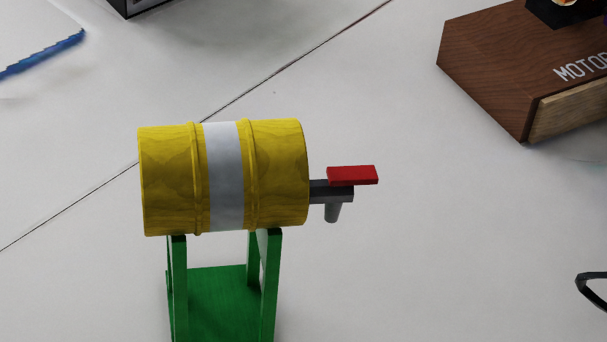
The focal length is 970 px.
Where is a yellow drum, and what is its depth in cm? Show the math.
Pixel: (241, 180)
Edge pixels: (140, 182), (308, 170)
Apparent size = √((308 - 140)² + (182 - 170)²) = 168 px
Physical size ≈ 8.8 cm
Distance from the camera = focal length · physical size / apparent size = 970 · 8.8 / 168 = 50.8 cm
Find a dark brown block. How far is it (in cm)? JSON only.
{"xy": [592, 39], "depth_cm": 80.0}
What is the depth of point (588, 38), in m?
0.800
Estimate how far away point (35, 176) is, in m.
0.728
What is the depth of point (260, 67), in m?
0.832
